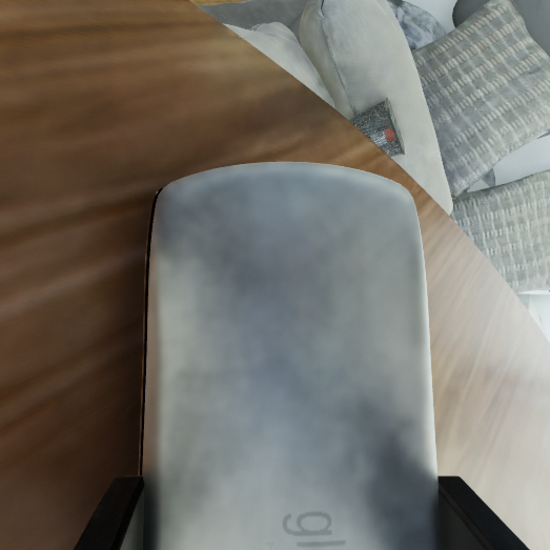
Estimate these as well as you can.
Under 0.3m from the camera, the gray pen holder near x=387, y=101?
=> No.
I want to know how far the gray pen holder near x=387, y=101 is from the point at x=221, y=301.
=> 0.704m.
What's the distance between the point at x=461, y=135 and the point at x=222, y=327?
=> 1.365m.
